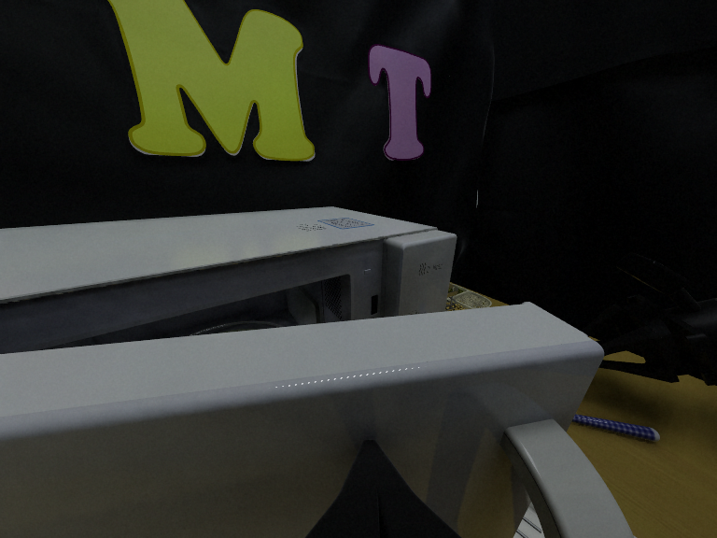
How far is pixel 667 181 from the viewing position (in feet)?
1.984

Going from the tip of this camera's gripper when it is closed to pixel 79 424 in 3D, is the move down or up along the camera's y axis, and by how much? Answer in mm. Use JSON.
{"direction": "up", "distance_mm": 25}

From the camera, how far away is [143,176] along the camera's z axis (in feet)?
1.404

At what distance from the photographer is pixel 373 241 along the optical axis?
0.220m

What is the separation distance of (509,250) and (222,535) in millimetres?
1115

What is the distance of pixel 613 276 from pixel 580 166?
37.9 centimetres

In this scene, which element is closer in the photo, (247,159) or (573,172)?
(247,159)

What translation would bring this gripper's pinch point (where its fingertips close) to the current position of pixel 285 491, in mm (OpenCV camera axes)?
(-28, 12, 1)

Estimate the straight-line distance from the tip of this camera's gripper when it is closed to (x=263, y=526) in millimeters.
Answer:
48

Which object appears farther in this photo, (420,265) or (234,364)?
(420,265)

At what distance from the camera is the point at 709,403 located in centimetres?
33.2

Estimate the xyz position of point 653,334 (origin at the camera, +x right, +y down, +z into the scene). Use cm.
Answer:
(33.6, 7.5, 25.7)

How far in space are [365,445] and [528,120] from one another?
1137 millimetres

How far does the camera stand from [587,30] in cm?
64.7

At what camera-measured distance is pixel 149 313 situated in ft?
0.457

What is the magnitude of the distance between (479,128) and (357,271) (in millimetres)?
994

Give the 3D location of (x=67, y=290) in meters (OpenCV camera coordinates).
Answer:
(-0.149, 0.011, 0.116)

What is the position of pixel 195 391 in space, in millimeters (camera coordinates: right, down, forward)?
(-44, 33, 61)

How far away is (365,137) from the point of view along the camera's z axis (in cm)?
66.2

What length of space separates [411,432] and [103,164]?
24.13 inches

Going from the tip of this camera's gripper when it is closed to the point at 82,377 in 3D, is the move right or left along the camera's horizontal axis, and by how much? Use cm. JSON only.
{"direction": "left", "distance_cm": 8.3}

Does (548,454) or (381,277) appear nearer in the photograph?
(548,454)

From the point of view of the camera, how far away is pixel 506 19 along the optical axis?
2.610ft

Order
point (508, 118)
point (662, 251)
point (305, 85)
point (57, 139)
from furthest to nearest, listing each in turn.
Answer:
1. point (508, 118)
2. point (662, 251)
3. point (305, 85)
4. point (57, 139)

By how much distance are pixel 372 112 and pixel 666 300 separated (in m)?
1.030

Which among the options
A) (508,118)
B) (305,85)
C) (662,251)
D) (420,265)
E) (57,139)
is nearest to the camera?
(420,265)

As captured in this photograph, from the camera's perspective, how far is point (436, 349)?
0.075 m
